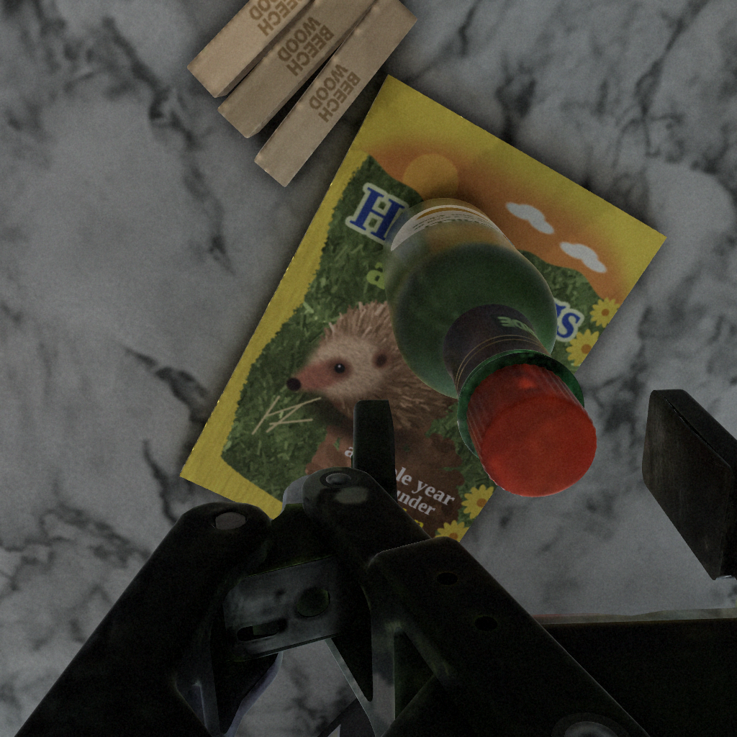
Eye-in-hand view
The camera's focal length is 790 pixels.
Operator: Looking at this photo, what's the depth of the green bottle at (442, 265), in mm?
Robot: around 220mm
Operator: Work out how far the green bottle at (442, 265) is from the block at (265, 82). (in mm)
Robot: around 111mm
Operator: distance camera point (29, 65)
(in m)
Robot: around 0.301m
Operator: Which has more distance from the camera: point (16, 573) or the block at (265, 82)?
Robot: point (16, 573)
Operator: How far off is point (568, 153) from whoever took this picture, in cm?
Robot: around 31.6cm
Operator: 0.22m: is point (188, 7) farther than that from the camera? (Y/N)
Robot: Y
